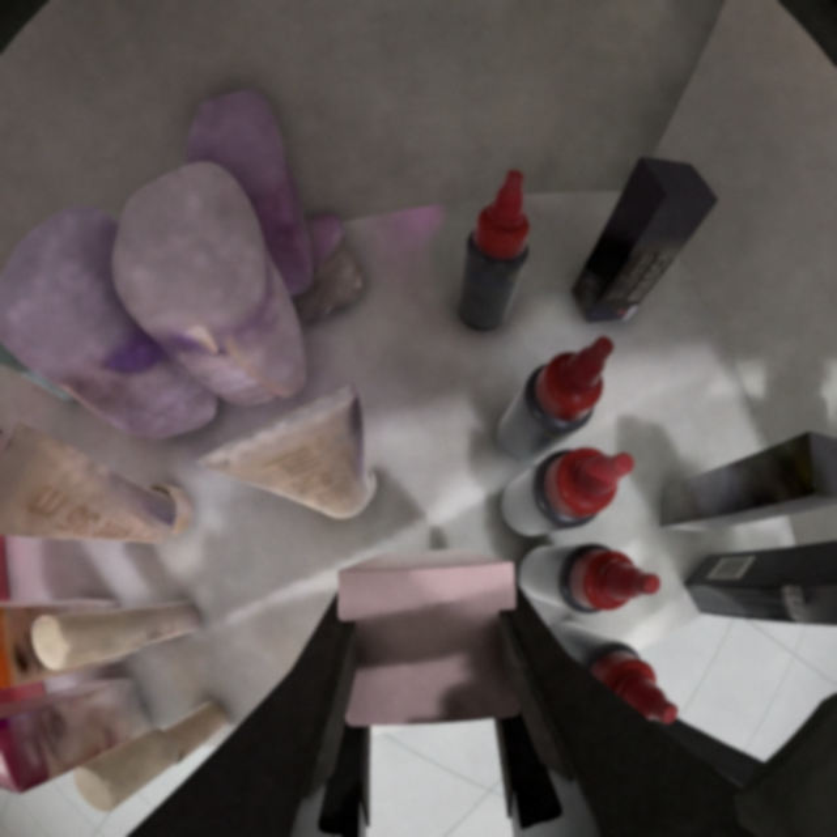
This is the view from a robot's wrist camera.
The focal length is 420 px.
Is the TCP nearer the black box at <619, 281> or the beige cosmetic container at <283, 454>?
the beige cosmetic container
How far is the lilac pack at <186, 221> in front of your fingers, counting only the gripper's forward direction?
53 mm
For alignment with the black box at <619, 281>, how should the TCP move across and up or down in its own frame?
right: 107 mm, then up: 48 mm
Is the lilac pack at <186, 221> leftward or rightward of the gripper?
left
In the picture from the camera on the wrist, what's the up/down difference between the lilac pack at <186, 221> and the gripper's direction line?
up: 83 mm
